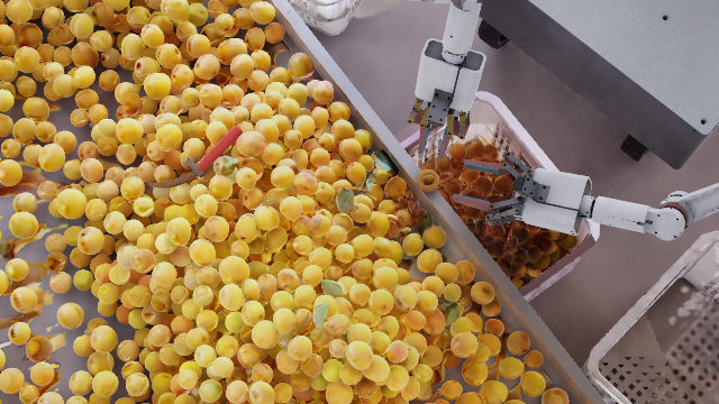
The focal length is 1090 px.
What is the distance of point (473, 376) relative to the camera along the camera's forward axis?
168.1 centimetres

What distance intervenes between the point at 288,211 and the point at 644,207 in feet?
1.731

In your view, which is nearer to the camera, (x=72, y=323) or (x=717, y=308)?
(x=72, y=323)

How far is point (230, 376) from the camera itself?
1628mm

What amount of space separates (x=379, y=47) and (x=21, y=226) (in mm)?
877

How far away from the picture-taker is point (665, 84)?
6.052ft

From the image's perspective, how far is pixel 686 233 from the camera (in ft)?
7.139

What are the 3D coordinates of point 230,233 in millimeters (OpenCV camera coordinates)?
(-201, 50, 1710)

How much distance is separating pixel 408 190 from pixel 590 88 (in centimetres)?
44.1

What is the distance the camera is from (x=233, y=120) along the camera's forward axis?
1.753 meters

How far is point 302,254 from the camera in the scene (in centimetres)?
167.6

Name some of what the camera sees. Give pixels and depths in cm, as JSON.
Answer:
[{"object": "empty crate", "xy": [622, 340], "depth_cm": 212.1}]

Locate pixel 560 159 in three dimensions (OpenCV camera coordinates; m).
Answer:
(0.409, -0.086, 2.227)

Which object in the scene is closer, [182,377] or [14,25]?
[182,377]

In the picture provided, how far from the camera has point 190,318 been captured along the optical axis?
1.674 m

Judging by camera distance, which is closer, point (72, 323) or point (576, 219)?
point (576, 219)

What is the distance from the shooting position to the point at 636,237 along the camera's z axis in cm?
217.8

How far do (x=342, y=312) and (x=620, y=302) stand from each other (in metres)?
0.741
